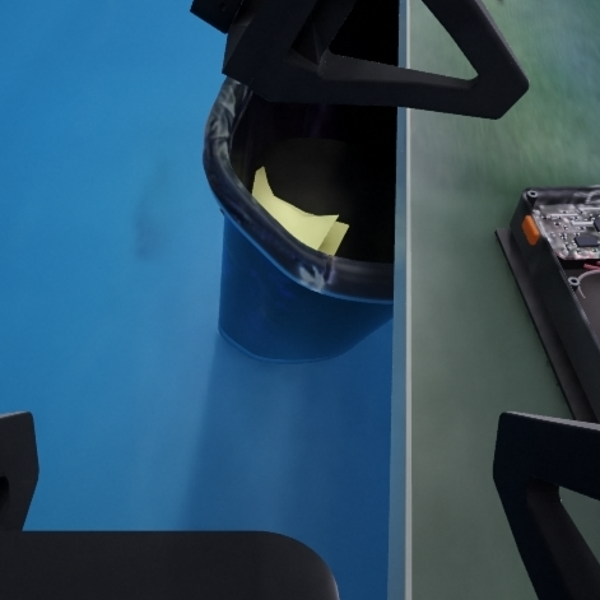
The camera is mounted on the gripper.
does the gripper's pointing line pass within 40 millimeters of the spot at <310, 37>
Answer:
Nope.
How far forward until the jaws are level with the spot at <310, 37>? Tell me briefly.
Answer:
About 92 millimeters.
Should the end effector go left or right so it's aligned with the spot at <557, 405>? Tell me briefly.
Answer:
right
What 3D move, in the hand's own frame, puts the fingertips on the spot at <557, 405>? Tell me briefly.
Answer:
Shift 106 millimeters right, 38 millimeters down and 96 millimeters forward.
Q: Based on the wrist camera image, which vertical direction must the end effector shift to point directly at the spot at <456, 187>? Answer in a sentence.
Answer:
It has to go up to point at the spot at <456, 187>.
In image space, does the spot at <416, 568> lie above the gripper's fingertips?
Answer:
Nope.
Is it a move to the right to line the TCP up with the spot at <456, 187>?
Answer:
Yep.
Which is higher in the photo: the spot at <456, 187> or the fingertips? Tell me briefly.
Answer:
In the photo, the spot at <456, 187> appears higher than the fingertips.
